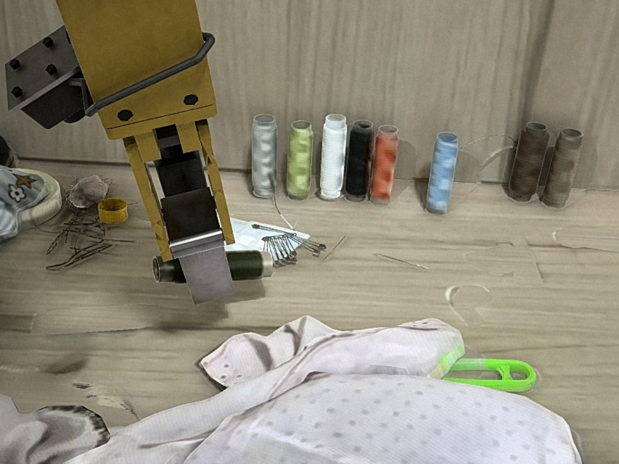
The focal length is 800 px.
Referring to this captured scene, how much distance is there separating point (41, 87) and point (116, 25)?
6.0 cm

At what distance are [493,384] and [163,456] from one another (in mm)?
174

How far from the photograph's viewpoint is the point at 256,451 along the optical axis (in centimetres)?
32.3

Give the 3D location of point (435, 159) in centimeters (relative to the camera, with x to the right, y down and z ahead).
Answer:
(8.3, -4.8, 53.2)

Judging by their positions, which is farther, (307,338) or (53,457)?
(307,338)

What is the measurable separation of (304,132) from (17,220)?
0.191 m

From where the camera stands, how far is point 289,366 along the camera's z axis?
0.368 metres

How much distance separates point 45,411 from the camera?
344 mm

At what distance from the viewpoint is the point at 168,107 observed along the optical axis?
0.279 metres

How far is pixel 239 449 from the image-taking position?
1.071 ft

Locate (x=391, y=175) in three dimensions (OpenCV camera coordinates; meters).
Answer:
(0.056, -0.039, 0.547)

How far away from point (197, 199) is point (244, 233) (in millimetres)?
170

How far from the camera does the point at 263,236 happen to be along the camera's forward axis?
516mm

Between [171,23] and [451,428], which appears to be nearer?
[171,23]

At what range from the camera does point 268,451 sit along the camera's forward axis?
1.050 ft

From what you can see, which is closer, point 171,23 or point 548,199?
point 171,23

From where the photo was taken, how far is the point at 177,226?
0.341 m
